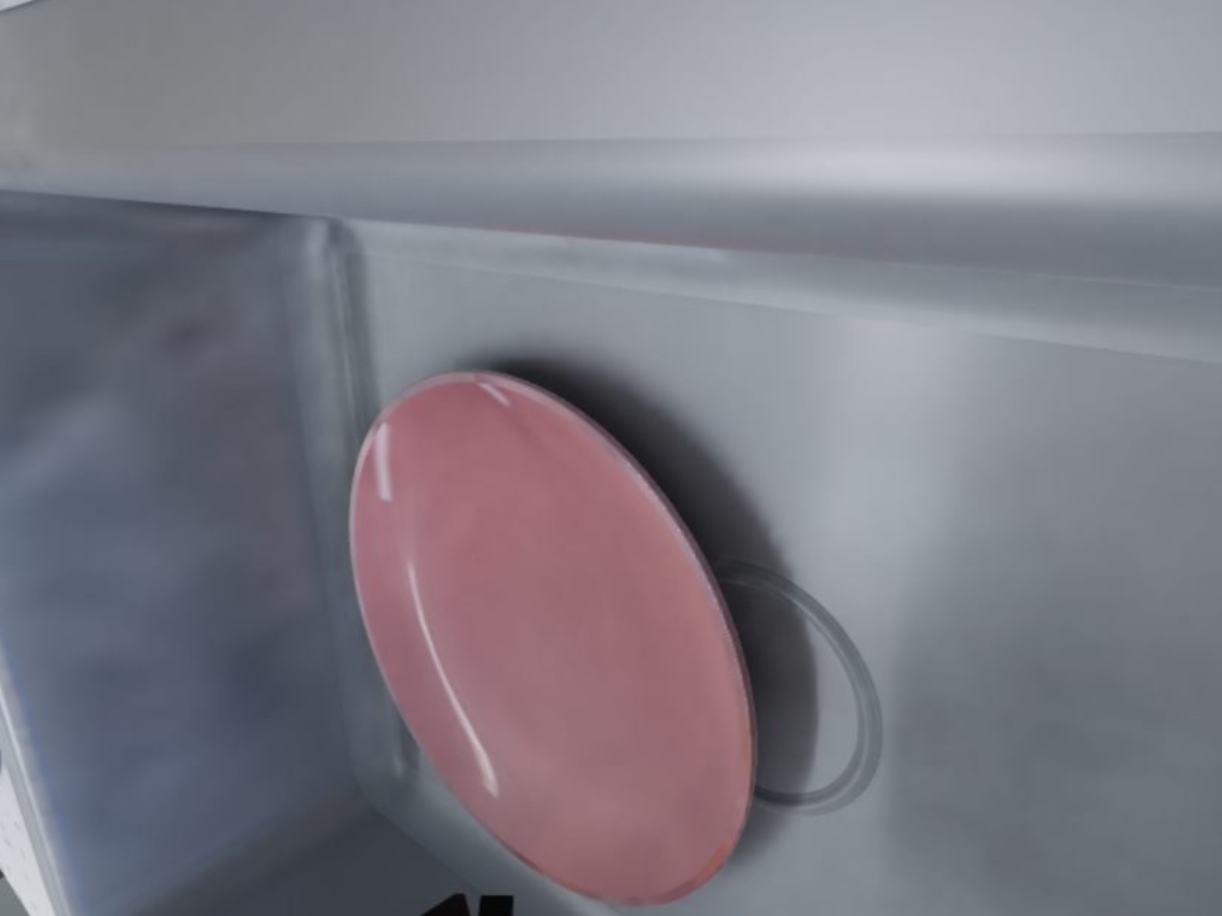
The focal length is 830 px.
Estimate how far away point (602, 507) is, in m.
0.13
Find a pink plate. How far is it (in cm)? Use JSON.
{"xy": [558, 682], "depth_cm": 15.4}
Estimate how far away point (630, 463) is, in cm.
11.6
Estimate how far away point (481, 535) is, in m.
0.16
